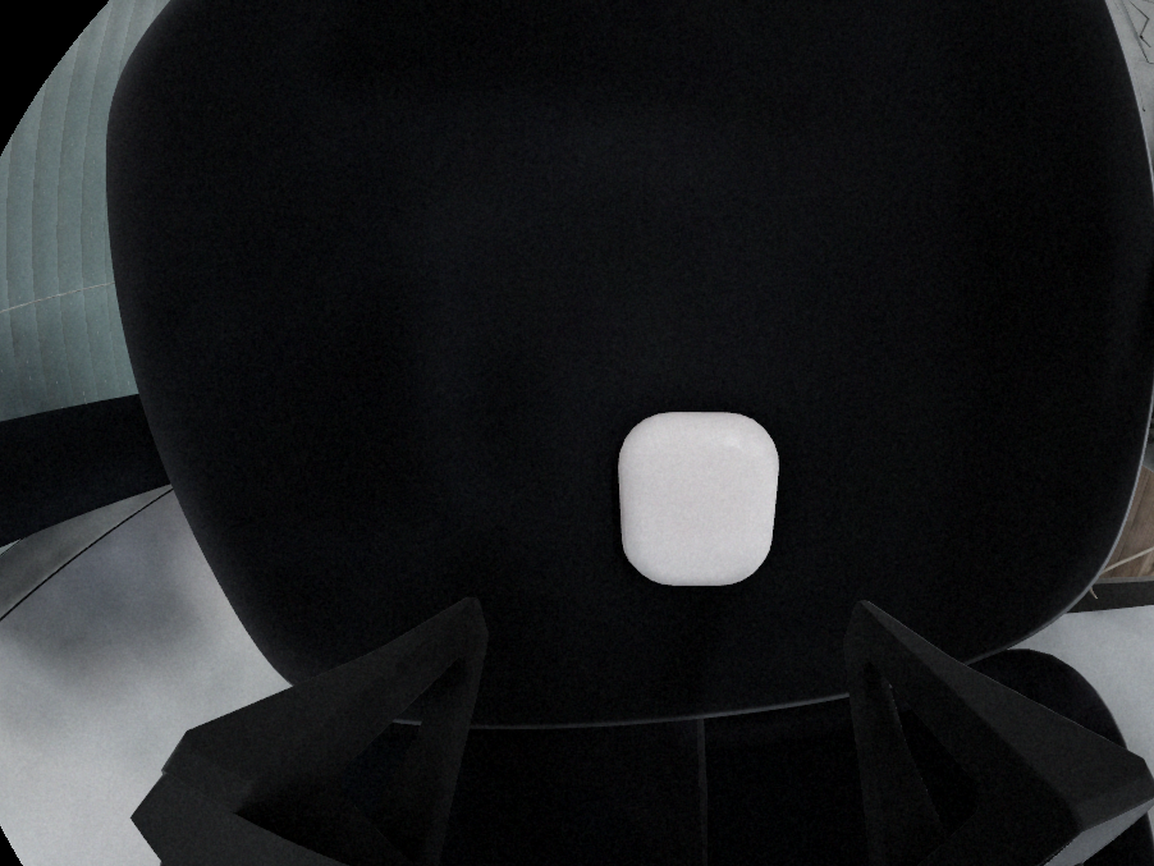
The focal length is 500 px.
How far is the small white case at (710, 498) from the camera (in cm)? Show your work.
True size ≈ 4.9 cm
Endpoints: (620, 498), (775, 498)
Size in the image = 775 − 620 = 155 px
Distance from the camera = focal length × true size ÷ size in the image = 500 × 4.9 ÷ 155 = 15.8 cm
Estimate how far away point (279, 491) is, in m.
0.19
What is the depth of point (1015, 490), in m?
0.17
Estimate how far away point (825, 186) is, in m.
0.13
